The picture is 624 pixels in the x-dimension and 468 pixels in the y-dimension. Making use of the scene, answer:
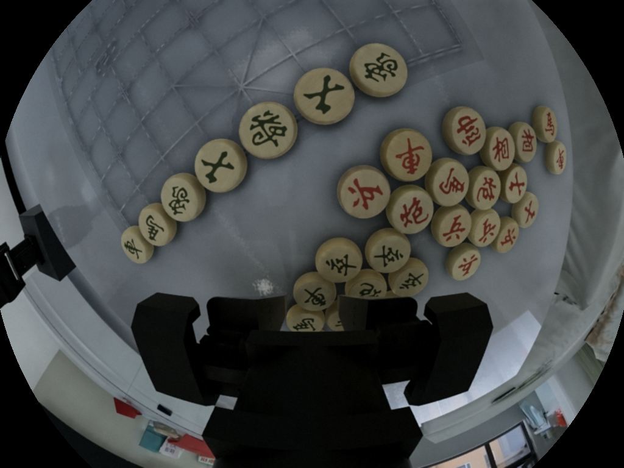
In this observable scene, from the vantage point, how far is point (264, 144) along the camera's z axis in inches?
4.86

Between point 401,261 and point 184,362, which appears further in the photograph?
point 401,261

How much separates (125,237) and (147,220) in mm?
40

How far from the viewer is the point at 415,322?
8.9 cm

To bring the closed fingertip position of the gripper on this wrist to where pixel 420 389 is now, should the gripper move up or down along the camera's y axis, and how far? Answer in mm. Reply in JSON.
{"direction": "down", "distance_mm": 24}

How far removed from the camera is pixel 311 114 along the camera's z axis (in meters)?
0.116

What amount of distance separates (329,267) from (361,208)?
0.167ft

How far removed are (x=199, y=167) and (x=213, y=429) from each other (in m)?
0.140

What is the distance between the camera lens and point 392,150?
0.127 meters

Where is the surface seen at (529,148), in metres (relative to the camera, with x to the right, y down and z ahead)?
(0.190, -0.074, 0.115)

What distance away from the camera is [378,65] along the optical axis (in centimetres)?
10.1

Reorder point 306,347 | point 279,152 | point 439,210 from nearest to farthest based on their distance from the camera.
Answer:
point 306,347
point 279,152
point 439,210

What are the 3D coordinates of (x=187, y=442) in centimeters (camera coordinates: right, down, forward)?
(-80.9, 135.7, 81.5)

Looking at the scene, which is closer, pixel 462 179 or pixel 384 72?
pixel 384 72

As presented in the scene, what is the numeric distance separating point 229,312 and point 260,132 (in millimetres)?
104

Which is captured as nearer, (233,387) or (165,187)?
(233,387)

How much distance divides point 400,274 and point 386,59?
0.157 meters

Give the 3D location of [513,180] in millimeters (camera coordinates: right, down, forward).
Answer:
(172, -46, 130)

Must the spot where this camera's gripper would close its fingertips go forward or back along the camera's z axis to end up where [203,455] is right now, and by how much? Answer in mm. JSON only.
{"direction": "forward", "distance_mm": 731}

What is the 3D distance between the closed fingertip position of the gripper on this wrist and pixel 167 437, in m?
1.729

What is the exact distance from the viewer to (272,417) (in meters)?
0.038

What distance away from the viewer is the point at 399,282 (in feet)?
0.566

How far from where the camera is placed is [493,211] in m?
0.144

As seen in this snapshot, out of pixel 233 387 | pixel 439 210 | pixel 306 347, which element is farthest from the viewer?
pixel 439 210

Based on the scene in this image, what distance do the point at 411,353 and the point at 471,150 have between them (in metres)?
0.140

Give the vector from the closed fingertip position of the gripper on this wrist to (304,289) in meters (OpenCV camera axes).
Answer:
(-0.006, -0.009, -0.002)

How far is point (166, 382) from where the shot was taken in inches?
3.09
